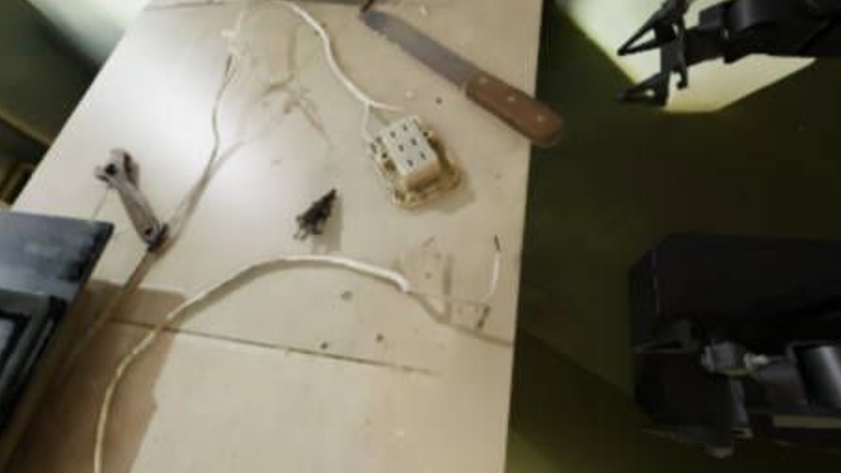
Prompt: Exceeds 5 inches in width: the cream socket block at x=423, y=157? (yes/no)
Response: No

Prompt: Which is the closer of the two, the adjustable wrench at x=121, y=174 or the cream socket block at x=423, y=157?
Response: The cream socket block, I think.

